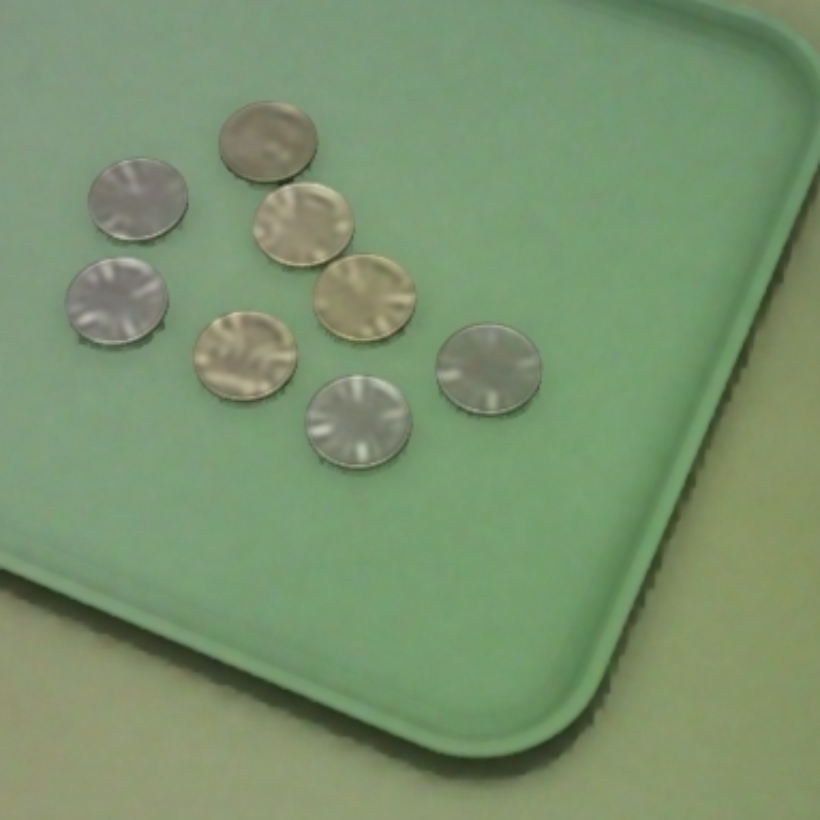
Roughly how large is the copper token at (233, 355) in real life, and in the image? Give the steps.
Real span ≈ 2.4 cm
Edge pixels: (192, 355), (297, 355)
Apparent span = 297 - 192 = 105 px
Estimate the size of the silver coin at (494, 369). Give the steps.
Real span ≈ 2.4 cm
Edge pixels: (435, 369), (541, 369)
Apparent span = 541 - 435 = 106 px
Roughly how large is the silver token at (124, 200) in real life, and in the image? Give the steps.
Real span ≈ 2.4 cm
Edge pixels: (88, 200), (187, 200)
Apparent span = 187 - 88 = 99 px
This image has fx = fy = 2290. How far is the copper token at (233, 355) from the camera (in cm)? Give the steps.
Distance = focal length * real span / apparent span = 2290 * 2.4 / 105 = 52.3 cm
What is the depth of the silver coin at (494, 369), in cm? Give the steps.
Distance = focal length * real span / apparent span = 2290 * 2.4 / 106 = 51.8 cm
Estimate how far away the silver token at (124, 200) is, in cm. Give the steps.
Distance = focal length * real span / apparent span = 2290 * 2.4 / 99 = 55.5 cm
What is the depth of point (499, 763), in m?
0.471
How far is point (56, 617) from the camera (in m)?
0.493
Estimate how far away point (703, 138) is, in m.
0.548
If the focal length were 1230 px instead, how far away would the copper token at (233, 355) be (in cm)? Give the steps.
Distance = focal length * real span / apparent span = 1230 * 2.4 / 105 = 28.1 cm
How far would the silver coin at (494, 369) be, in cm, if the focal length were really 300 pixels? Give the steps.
Distance = focal length * real span / apparent span = 300 * 2.4 / 106 = 6.8 cm
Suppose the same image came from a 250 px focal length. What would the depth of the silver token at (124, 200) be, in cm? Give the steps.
Distance = focal length * real span / apparent span = 250 * 2.4 / 99 = 6.1 cm
